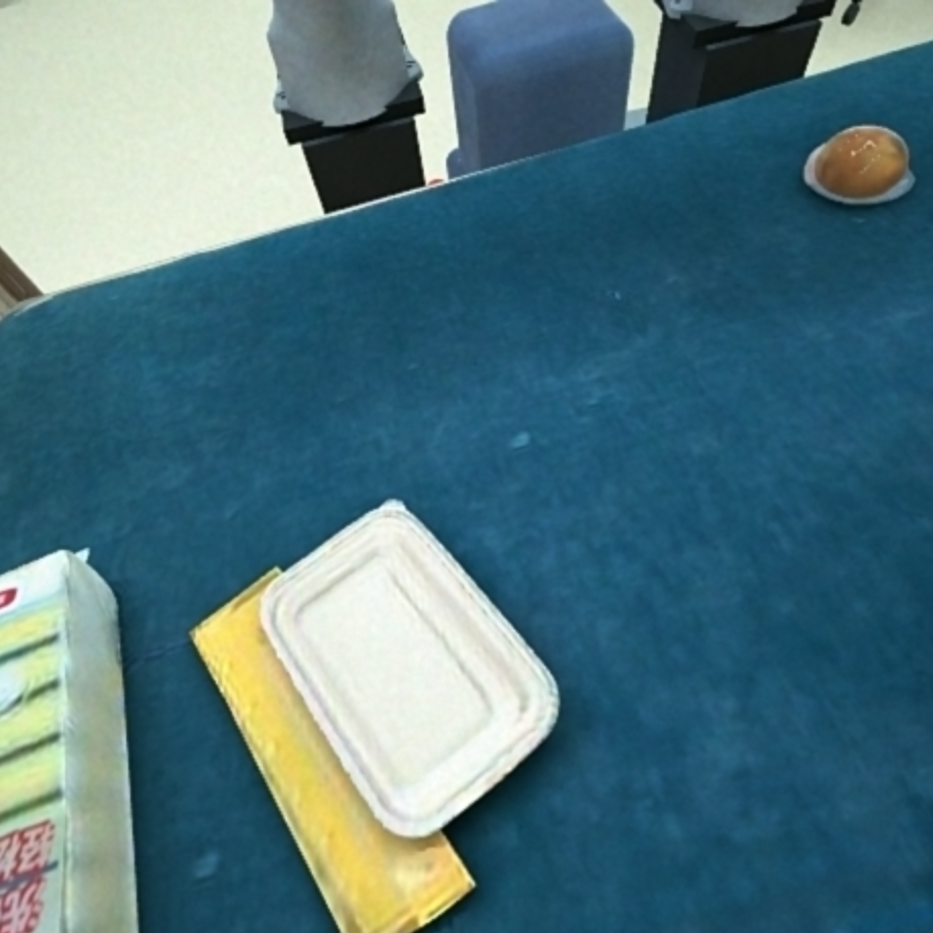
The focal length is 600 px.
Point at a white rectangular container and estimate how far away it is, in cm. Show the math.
Location: (422, 724)
Opposite edges: (309, 554), (494, 785)
Apparent span = sqrt((494 - 309)^2 + (785 - 554)^2) = 296 px
True span ≈ 18.8 cm
Distance = focal length * true span / apparent span = 600 * 18.8 / 296 = 38.1 cm
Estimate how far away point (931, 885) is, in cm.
31.7
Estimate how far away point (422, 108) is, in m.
0.723
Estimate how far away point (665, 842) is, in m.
0.340
